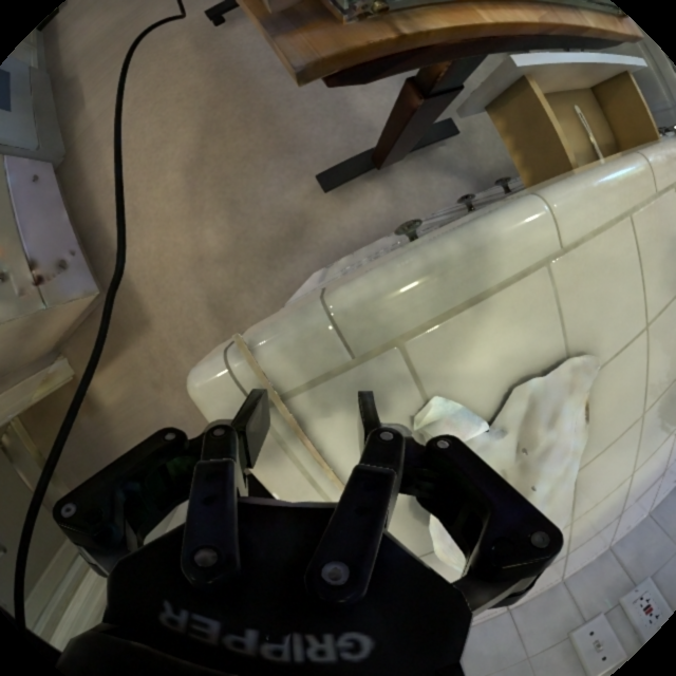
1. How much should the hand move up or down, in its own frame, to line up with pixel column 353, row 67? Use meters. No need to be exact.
The gripper's vertical error to pixel column 353, row 67, expressed in its own frame, is 0.26 meters up.
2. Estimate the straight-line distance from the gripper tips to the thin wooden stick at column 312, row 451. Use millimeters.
54 millimeters in a straight line.
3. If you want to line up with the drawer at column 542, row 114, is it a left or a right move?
Looks like right.
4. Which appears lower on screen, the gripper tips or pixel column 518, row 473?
In the frame, pixel column 518, row 473 appears lower than the gripper tips.
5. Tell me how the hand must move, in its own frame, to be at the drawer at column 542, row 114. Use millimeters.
The gripper should go 232 millimeters right, 247 millimeters up and 129 millimeters forward.
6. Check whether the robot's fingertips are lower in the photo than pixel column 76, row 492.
No.
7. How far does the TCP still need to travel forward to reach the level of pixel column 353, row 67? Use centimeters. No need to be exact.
13 centimeters.
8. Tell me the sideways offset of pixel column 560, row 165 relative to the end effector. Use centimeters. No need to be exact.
It's 26 centimeters right.
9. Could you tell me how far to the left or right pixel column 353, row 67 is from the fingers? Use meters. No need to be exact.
For pixel column 353, row 67: 0.03 meters right.
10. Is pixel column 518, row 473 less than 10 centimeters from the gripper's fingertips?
No.
